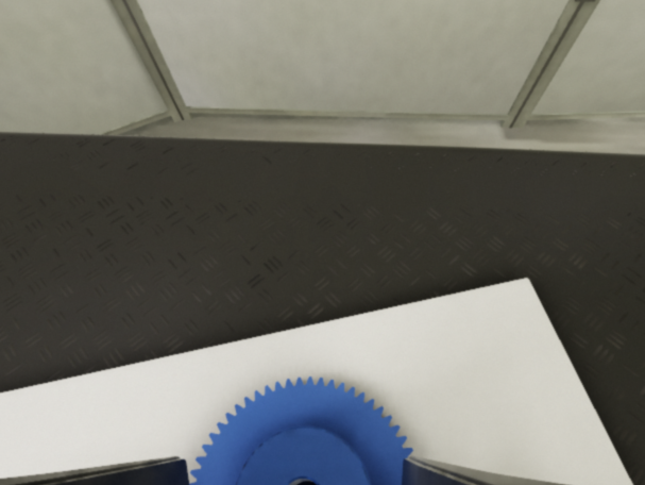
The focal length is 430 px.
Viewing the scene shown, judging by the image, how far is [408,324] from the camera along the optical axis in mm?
143

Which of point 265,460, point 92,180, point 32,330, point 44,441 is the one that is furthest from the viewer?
point 92,180

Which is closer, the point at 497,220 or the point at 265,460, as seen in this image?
the point at 265,460

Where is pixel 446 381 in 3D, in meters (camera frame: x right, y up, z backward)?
(0.039, -0.043, -0.133)

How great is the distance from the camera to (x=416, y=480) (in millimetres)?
75

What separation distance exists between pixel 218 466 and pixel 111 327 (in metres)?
0.07

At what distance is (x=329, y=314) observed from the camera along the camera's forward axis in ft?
0.50

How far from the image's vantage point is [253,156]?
0.615 feet

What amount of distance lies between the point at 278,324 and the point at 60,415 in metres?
0.07

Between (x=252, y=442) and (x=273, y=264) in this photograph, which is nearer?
(x=252, y=442)

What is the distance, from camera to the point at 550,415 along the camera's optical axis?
12.7 cm

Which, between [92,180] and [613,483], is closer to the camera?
[613,483]

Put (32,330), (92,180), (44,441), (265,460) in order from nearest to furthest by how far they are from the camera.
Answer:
(265,460)
(44,441)
(32,330)
(92,180)

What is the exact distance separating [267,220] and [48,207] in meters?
0.09

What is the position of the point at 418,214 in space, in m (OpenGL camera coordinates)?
(0.039, 0.012, -0.172)

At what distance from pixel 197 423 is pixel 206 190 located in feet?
0.30

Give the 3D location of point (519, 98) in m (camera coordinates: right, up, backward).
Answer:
(0.518, 0.380, -1.095)

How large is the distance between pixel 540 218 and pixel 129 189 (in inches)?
6.71

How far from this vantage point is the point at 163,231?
171 mm

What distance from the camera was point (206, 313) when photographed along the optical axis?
6.04 inches

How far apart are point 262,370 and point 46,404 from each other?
6.6cm

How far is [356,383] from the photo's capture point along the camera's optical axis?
0.13 meters

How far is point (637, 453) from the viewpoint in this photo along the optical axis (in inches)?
4.96
